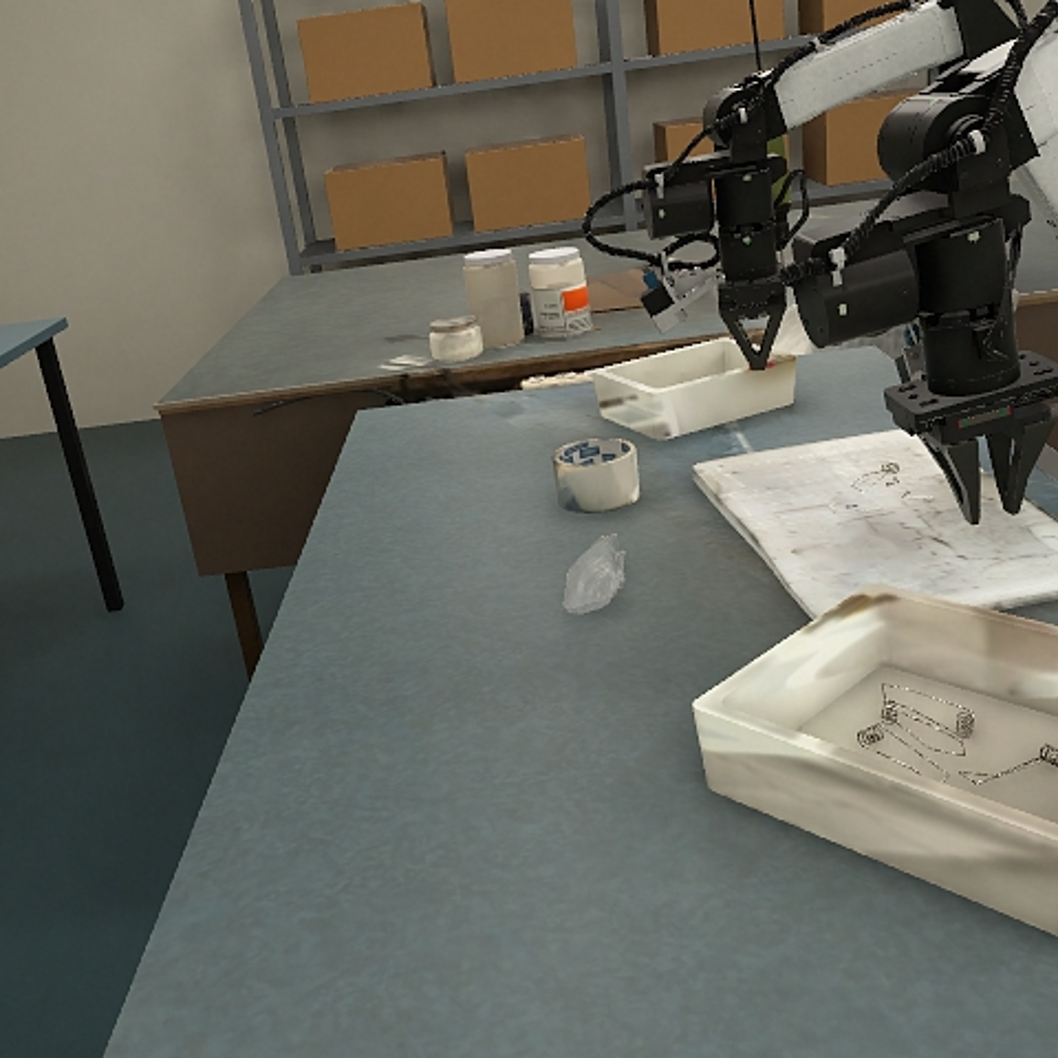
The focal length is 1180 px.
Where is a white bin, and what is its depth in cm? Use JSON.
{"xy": [642, 391], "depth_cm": 135.7}
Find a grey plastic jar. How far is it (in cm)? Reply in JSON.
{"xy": [492, 318], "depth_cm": 187.9}
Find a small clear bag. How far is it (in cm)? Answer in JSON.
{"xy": [600, 574], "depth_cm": 97.2}
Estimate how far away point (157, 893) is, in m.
1.920
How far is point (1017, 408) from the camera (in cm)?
76.8
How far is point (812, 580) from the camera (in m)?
0.953
